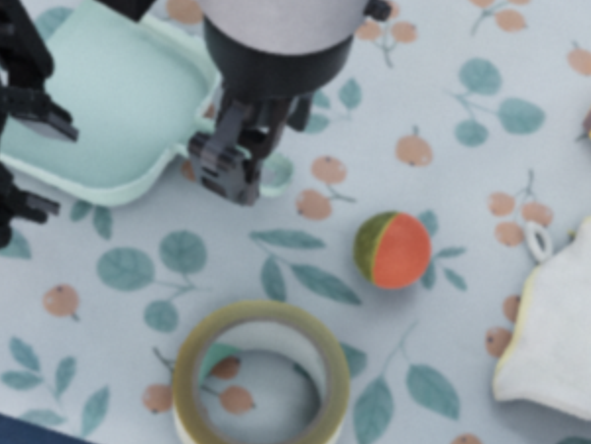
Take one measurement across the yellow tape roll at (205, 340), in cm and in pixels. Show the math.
Physical size ≈ 9.9 cm
Edges: (172, 393), (349, 393)
Apparent size = 349 - 172 = 177 px
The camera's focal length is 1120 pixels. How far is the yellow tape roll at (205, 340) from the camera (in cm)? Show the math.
Distance from the camera = focal length · physical size / apparent size = 1120 · 9.9 / 177 = 62.6 cm
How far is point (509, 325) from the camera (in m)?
0.72
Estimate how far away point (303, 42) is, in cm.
50.2
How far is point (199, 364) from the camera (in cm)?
63.4
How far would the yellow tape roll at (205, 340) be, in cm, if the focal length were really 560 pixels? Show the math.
Distance from the camera = focal length · physical size / apparent size = 560 · 9.9 / 177 = 31.3 cm
